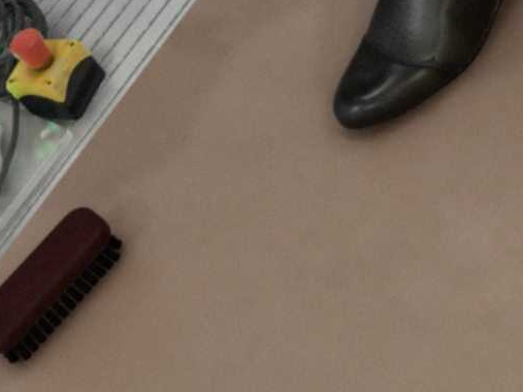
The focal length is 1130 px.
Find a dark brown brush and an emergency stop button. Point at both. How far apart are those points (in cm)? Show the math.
Dark brown brush: at (46, 272), depth ≈ 93.5 cm
Emergency stop button: at (66, 64), depth ≈ 129.1 cm
Offset in the image plane ≈ 19.4 cm
Depth offset = 129.1 - 93.5 = 35.6 cm
Total distance = √(offset in the image plane² + depth offset²) = √(19.4² + 35.6²) = 40.5 cm
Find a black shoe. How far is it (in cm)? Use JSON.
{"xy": [404, 68], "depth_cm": 92.8}
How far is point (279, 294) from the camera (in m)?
0.880
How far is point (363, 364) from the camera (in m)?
0.812
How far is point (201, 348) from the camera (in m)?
0.877
